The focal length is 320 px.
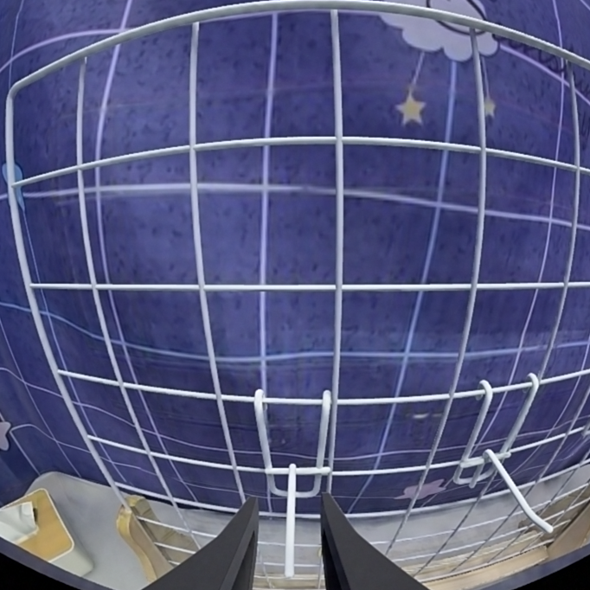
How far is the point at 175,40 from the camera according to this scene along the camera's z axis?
14.4 cm

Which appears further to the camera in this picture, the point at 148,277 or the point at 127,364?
the point at 127,364

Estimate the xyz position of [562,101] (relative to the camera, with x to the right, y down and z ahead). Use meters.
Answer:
(0.197, -0.139, 0.143)

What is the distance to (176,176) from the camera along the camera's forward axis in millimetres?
171

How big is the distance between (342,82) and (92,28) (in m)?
0.172

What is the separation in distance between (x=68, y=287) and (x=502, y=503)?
569 millimetres

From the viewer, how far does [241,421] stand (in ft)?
0.755

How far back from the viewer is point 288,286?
0.110 meters

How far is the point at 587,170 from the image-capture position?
0.085m

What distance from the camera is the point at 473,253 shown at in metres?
0.183

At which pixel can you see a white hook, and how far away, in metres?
[324, 423], 0.126 metres

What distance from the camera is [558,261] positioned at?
7.68 inches

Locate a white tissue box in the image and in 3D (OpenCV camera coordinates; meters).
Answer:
(75,560), at (-0.260, 0.321, 0.221)

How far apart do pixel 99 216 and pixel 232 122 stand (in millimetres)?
100

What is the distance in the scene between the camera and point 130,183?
165 millimetres

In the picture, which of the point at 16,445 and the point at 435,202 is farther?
the point at 16,445

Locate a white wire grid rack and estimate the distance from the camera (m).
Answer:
(147, 540), 0.196 m

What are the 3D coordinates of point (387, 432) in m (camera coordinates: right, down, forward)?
(0.080, 0.121, 0.252)

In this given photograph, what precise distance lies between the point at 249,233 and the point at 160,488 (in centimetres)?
39.1

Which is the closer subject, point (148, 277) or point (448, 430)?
point (148, 277)
